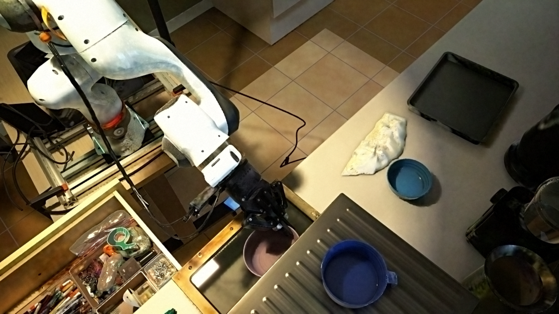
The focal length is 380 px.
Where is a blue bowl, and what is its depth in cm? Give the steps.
Position in the image: (346, 276)
Opposite edges: (329, 296), (379, 252)
Size in the image = sqrt((379 - 329)**2 + (296 - 252)**2) = 67 px
Real size ~ 11.1 cm
Depth = focal length * real size / size in the image = 380 * 11.1 / 67 = 63.0 cm
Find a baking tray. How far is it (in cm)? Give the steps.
Position in the image: (476, 111)
Opposite edges: (425, 76), (501, 115)
Size in the image = sqrt((501 - 425)**2 + (115 - 76)**2) = 85 px
Real size ~ 24.9 cm
Depth = focal length * real size / size in the image = 380 * 24.9 / 85 = 111.3 cm
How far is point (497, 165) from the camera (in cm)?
106.7
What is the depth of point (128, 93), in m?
1.381
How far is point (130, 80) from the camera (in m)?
1.345
